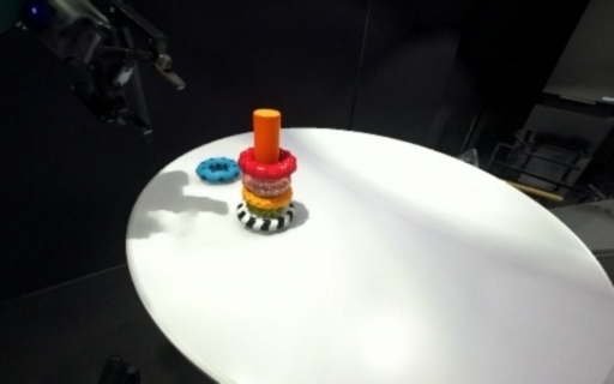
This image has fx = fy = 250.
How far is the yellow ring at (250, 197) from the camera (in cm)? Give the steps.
True size ≈ 7.8 cm
Opposite edges: (243, 197), (291, 198)
Apparent size = √((291 - 243)² + (198 - 197)²) = 48 px
Distance from the camera = focal length × true size / apparent size = 250 × 7.8 / 48 = 40.6 cm
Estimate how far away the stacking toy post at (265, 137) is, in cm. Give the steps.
True size ≈ 3.8 cm
Opposite edges: (254, 137), (279, 137)
Apparent size = 279 - 254 = 25 px
Distance from the camera = focal length × true size / apparent size = 250 × 3.8 / 25 = 38.0 cm
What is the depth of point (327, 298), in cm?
33.6
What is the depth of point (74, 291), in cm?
146.9
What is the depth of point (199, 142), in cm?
155.7
